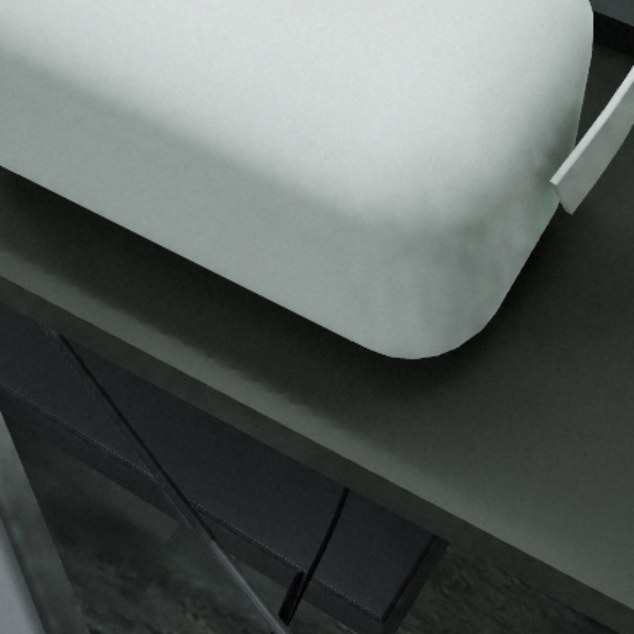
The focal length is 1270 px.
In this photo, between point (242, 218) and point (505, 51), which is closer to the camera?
point (505, 51)

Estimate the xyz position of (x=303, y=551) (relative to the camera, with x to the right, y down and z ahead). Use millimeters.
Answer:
(-11, 185, 1004)

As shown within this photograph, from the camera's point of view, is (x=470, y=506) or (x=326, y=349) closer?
(x=470, y=506)

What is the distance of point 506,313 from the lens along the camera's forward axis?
32.2 cm

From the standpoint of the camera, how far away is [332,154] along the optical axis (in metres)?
0.242

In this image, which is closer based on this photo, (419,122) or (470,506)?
(419,122)

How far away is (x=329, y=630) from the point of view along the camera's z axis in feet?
3.838

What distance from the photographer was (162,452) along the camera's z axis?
3.448ft

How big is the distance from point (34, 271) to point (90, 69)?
0.296ft

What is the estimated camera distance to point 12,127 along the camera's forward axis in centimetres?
30.3

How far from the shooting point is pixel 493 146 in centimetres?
24.2

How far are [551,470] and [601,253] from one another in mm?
62

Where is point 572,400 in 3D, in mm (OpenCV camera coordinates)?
(63, 21, 310)

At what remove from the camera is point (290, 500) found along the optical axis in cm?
102.4

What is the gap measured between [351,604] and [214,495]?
142mm

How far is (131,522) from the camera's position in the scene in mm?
1231

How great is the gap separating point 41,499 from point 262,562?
30.4cm

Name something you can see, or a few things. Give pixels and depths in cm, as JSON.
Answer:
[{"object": "white rounded box", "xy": [181, 41], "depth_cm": 25.1}]
